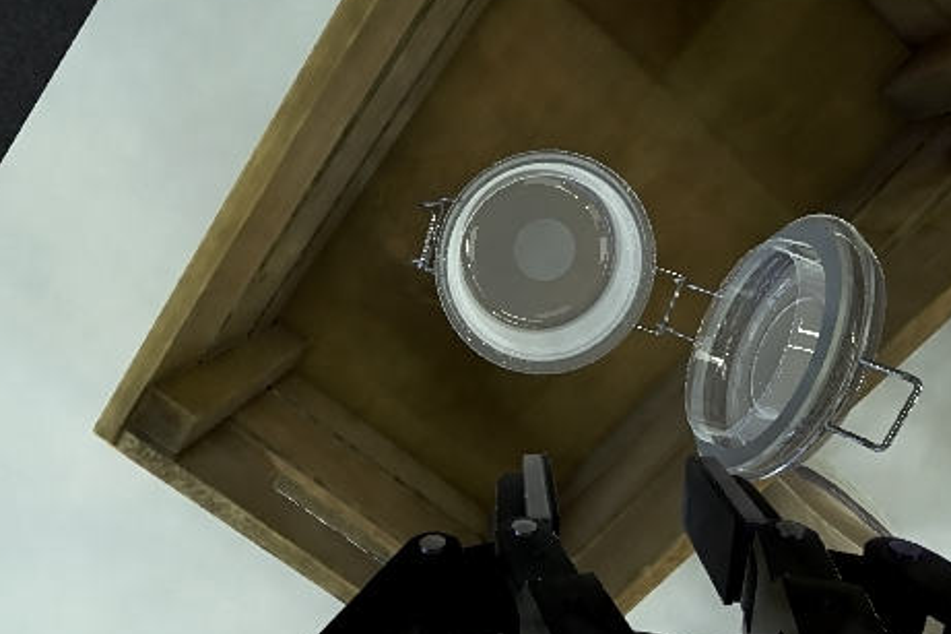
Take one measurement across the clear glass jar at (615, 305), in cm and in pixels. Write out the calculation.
Actual size ~ 17.8 cm
Edges: (420, 258), (920, 379)
Size in pixels = sqrt((920 - 420)**2 + (379 - 258)**2) = 514 px
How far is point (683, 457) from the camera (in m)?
0.269
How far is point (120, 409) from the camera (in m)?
0.230
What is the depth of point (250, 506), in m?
0.245
